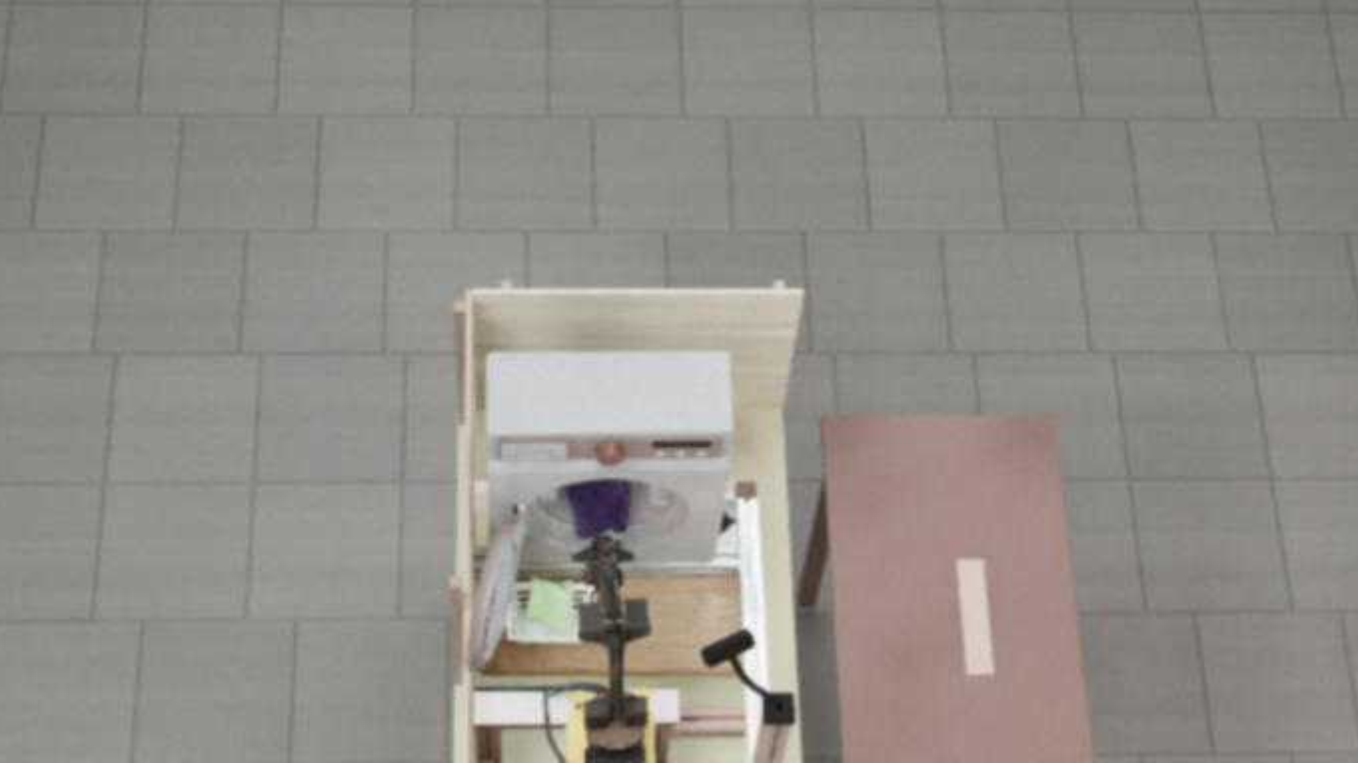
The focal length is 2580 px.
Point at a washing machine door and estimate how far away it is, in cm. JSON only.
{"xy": [478, 650], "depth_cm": 397.1}
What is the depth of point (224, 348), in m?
5.474
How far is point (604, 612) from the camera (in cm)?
388.9
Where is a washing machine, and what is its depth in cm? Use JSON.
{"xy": [530, 396], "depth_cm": 393.6}
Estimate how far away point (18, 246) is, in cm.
556.9
